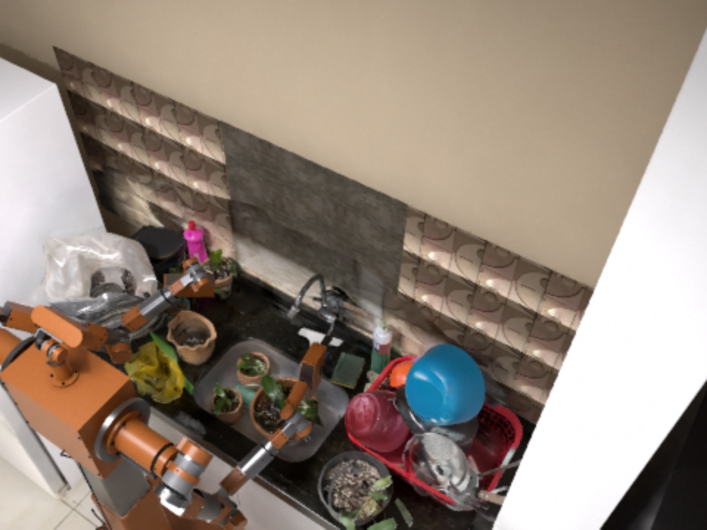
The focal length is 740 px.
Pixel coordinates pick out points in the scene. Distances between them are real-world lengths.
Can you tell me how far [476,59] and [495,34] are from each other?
7.6cm

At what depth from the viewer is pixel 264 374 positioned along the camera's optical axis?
7.926ft

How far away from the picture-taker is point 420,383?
2.04 meters

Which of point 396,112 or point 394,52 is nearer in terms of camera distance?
point 394,52

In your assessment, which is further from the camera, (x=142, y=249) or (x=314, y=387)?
(x=142, y=249)

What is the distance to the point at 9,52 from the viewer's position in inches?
102.99

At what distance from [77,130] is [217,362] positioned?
3.377 ft

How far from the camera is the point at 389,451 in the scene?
2164 millimetres

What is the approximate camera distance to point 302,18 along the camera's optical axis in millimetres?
1745

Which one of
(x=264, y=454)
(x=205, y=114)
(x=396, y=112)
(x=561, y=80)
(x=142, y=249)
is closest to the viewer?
(x=561, y=80)

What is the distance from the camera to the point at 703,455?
1.40 metres

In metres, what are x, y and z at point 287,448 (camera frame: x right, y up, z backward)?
(-0.214, -0.598, -2.402)

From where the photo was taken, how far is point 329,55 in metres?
1.77

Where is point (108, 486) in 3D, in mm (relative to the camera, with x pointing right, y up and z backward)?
(-680, -615, -2028)

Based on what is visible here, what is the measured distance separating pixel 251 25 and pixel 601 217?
0.97m

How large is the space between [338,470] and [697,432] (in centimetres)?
103.2

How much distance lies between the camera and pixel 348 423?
215.0 centimetres
